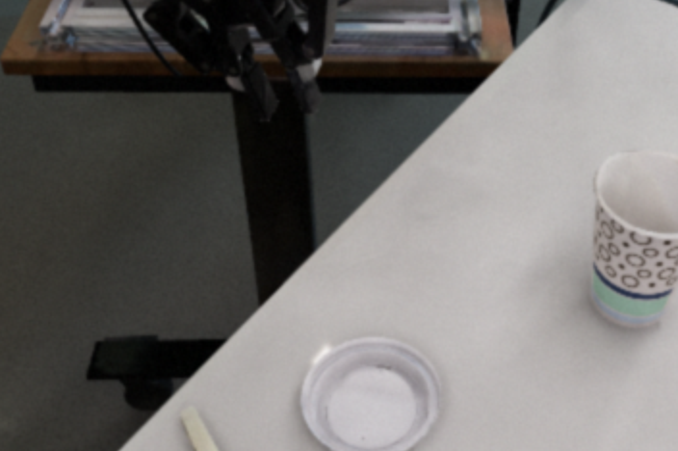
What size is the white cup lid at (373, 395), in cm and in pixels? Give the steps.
True span: about 9.0 cm
Endpoints: (324, 445), (417, 352)
Apparent span = sqrt((417 - 324)^2 + (445 - 352)^2) = 132 px
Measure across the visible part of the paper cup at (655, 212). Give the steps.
True span: about 13.1 cm
Endpoints: (653, 323), (657, 150)
Apparent span = sqrt((657 - 653)^2 + (323 - 150)^2) = 173 px
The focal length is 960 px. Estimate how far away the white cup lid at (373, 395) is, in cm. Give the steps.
Depth = focal length * true span / apparent span = 960 * 9.0 / 132 = 65.5 cm
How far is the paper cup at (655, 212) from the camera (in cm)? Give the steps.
Depth = focal length * true span / apparent span = 960 * 13.1 / 173 = 72.7 cm
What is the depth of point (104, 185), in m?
2.015
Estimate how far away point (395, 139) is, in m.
2.198
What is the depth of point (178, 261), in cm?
186.8
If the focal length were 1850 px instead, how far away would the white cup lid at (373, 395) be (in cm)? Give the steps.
Depth = focal length * true span / apparent span = 1850 * 9.0 / 132 = 126.1 cm
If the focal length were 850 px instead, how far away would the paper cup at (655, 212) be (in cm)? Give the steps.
Depth = focal length * true span / apparent span = 850 * 13.1 / 173 = 64.4 cm
